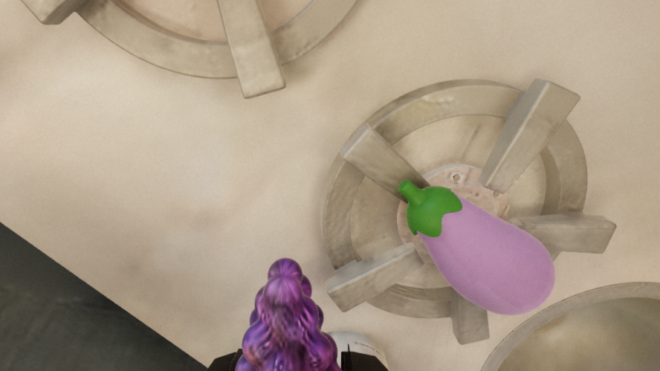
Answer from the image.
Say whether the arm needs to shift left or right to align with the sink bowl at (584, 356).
Right
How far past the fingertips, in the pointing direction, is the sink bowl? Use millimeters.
139 millimeters
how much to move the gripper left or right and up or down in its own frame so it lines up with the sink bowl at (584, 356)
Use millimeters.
237 millimeters to the right, then 119 millimeters down
